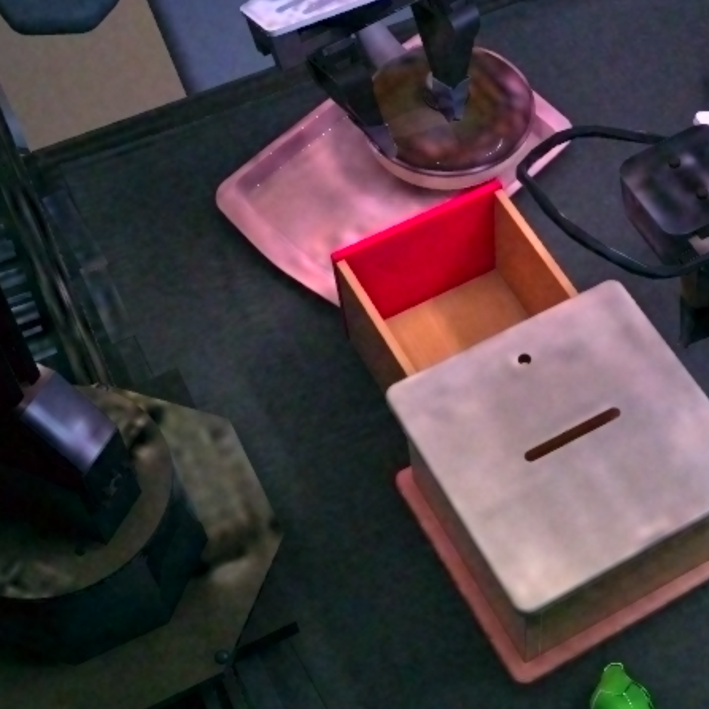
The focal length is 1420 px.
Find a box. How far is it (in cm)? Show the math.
Position in the image: (458, 325)
Opposite edges: (420, 214), (659, 611)
Span in pixels = √((659 − 420)² + (611 − 214)²) = 463 px
Actual span ≈ 27.2 cm
Distance from the camera = focal length × actual span ÷ span in pixels = 1420 × 27.2 ÷ 463 = 83.4 cm
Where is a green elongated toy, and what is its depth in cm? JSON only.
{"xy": [614, 695], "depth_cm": 75.0}
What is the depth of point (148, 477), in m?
0.73
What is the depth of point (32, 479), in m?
0.68
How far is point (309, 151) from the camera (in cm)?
99.3
